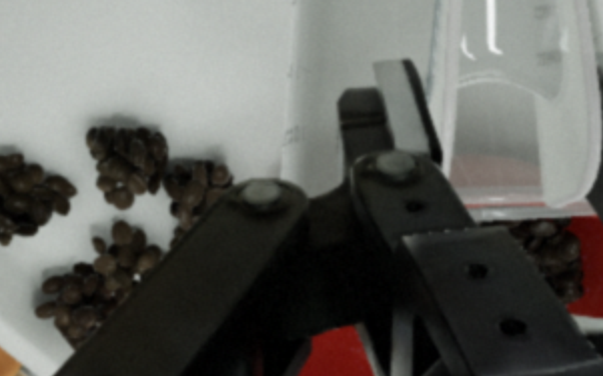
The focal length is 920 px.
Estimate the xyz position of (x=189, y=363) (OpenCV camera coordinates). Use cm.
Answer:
(-1.1, 1.7, 9.3)

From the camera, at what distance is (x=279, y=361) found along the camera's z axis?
0.122 m

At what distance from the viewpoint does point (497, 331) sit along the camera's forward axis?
0.088m

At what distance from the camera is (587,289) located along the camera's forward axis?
0.396 m

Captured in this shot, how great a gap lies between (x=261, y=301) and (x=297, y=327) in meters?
0.017

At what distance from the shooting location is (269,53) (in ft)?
1.067

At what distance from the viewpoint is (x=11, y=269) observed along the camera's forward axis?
1.278 ft

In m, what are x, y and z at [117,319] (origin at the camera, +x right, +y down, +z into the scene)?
(-0.019, 0.014, 0.098)

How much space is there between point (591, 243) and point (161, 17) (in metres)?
0.198

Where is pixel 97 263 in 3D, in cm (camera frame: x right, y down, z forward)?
(-8.2, 3.0, 37.2)

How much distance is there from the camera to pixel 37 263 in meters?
0.397

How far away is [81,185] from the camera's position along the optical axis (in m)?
0.367

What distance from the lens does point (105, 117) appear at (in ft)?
1.125

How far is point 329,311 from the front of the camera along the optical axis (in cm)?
12.3
